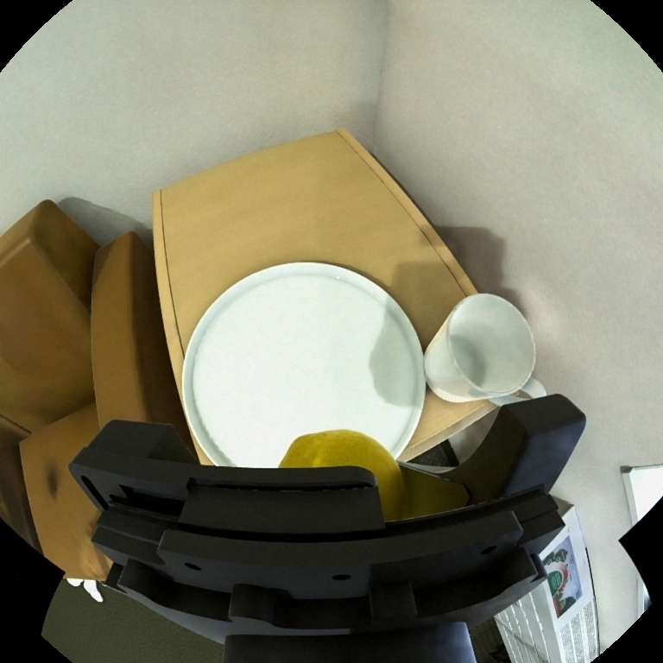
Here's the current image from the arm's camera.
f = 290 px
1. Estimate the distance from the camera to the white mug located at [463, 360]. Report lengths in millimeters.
Roughly 310mm.
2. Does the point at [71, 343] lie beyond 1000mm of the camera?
No.
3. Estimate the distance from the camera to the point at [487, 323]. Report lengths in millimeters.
Roughly 269mm.
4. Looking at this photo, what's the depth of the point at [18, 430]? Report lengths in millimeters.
Roughly 481mm.
